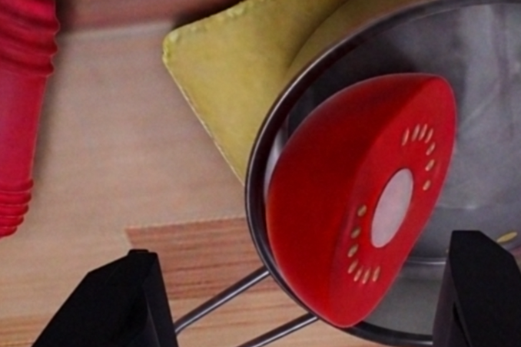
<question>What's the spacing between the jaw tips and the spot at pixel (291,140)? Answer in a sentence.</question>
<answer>From the fingertips, the distance to the spot at pixel (291,140) comes to 3.7 centimetres.</answer>
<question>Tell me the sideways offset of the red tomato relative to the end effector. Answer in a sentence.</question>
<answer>The off-center distance of the red tomato from the gripper centerline is 1.3 centimetres to the right.</answer>
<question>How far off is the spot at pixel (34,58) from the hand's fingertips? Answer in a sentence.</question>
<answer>The straight-line distance between the gripper tips and the spot at pixel (34,58) is 8.4 centimetres.</answer>
